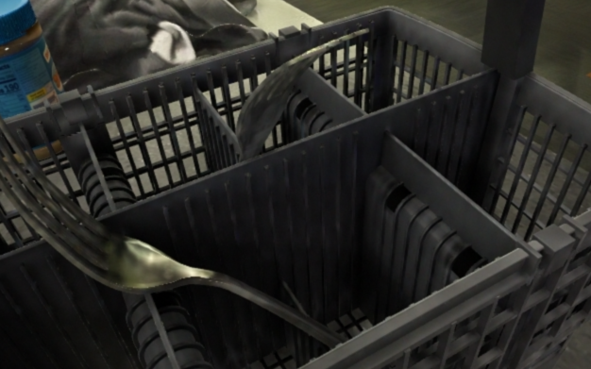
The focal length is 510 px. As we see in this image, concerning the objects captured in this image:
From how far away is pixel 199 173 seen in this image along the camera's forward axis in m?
0.249

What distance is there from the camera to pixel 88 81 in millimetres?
500

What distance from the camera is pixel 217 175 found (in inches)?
6.45

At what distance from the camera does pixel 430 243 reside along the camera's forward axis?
7.02 inches

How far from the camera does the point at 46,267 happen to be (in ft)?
0.499

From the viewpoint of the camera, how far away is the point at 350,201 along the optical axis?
0.207 m

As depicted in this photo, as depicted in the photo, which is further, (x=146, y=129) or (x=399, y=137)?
(x=146, y=129)

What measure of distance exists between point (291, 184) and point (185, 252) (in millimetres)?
44

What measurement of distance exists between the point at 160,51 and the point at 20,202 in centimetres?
44.7

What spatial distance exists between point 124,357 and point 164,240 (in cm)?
5.7

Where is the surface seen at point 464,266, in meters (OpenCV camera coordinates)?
(0.055, 0.027, 0.167)

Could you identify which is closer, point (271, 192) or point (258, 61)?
point (271, 192)

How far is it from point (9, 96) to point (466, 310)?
39.0 centimetres

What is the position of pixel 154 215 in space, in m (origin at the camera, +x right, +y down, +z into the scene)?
(-0.044, 0.010, 0.161)

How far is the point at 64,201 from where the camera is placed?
14.0 centimetres

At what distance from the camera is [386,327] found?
120 mm

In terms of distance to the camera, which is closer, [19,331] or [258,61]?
[19,331]
